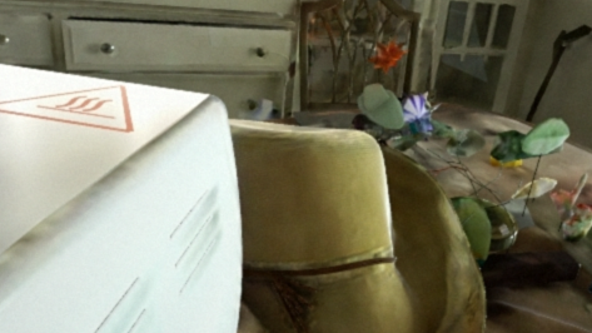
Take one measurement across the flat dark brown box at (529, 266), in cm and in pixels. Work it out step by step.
Actual size ≈ 2.8 cm
Opposite edges: (528, 251), (531, 283)
Size in pixels = √((531 − 528)² + (283 − 251)²) = 32 px
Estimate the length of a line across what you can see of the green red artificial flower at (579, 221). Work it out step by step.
Actual size ≈ 4.5 cm
Opposite edges: (567, 241), (591, 205)
Size in pixels = √((591 − 567)² + (241 − 205)²) = 43 px
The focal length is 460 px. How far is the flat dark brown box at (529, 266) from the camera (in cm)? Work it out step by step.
Depth = focal length × actual size ÷ size in pixels = 460 × 2.8 ÷ 32 = 40.2 cm
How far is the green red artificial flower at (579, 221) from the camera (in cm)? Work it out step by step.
Depth = focal length × actual size ÷ size in pixels = 460 × 4.5 ÷ 43 = 48.1 cm
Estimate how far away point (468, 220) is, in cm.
40.2
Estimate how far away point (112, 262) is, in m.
0.121
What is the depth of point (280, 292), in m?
0.281
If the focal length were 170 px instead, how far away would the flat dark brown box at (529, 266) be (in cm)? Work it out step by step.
Depth = focal length × actual size ÷ size in pixels = 170 × 2.8 ÷ 32 = 14.9 cm
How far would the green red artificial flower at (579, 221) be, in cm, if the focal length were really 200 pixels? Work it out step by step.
Depth = focal length × actual size ÷ size in pixels = 200 × 4.5 ÷ 43 = 20.9 cm
